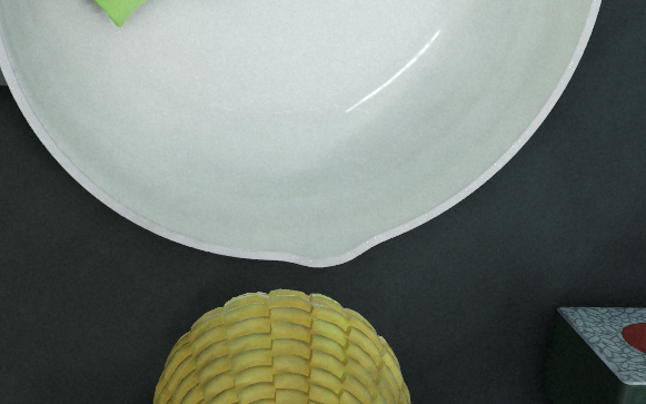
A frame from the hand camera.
**How far is the spot at (333, 96) from me, looking through this camera? Use cm. No need to be exact. Write numbers in words.**
Twenty-seven centimetres

**Please report the distance between the lens and the spot at (481, 286). Use cm. No need to be exact. Write numbers in words.**
Thirty centimetres

**In this picture, how far from the camera is the spot at (461, 392)? Use cm. No need to be exact. Write numbers in words.**
Thirty-one centimetres

